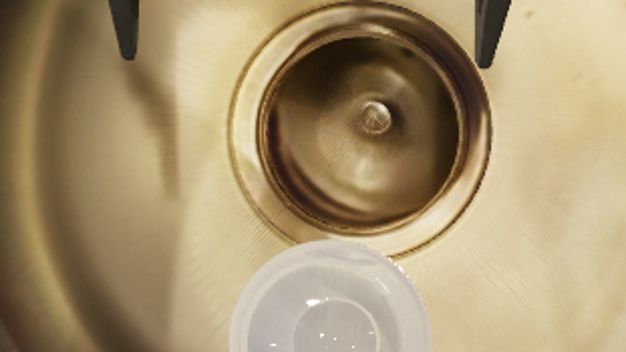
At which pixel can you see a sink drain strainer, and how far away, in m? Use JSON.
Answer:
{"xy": [371, 153], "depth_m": 0.731}

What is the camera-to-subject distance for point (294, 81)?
738mm

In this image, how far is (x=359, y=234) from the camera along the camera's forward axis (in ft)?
2.431

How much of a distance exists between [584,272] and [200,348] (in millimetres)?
166

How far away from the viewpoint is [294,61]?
0.774m

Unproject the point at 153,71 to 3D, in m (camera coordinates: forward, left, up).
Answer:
(0.735, 0.068, 0.045)

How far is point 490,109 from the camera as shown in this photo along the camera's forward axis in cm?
73.6

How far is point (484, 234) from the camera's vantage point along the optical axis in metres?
0.736

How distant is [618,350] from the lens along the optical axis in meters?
0.726

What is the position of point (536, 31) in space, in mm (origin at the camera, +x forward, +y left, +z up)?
(735, -95, 62)

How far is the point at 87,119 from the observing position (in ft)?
2.405

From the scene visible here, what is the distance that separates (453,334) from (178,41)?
0.172 m

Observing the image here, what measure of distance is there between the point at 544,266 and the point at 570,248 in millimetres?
13

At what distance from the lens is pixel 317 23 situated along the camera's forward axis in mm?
737
